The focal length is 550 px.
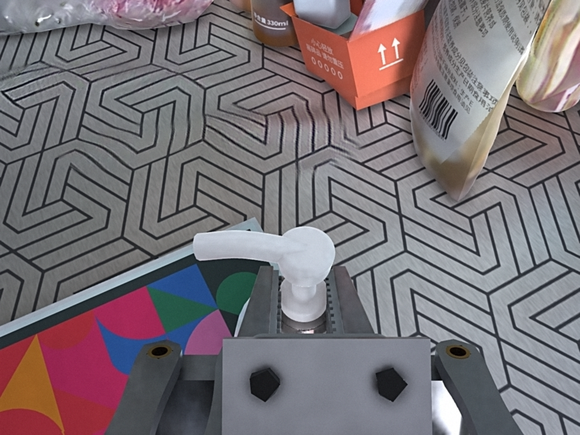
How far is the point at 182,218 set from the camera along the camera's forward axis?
1.325ft

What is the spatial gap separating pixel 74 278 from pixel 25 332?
2.70 inches

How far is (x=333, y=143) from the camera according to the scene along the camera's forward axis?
0.443 m

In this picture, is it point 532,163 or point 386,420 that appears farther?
point 532,163

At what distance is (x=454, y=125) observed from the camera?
0.370 meters

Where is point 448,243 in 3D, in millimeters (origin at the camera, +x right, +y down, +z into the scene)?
(113, 18, 391)

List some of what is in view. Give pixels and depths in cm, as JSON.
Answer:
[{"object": "snack bag", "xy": [448, 63], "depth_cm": 36.1}]

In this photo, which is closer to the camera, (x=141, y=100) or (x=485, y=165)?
(x=485, y=165)

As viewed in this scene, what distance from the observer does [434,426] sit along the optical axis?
13.9cm

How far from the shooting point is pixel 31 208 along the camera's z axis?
40.9cm

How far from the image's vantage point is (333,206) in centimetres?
40.9

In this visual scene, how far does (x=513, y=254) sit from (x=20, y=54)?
45.7cm

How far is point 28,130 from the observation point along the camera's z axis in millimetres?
452

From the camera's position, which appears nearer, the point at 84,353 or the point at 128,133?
the point at 84,353

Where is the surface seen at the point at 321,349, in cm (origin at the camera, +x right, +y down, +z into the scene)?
(0.4, 1.7, 7.1)

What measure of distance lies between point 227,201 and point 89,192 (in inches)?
4.17

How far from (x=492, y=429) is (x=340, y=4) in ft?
1.235

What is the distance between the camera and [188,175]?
42.6 cm
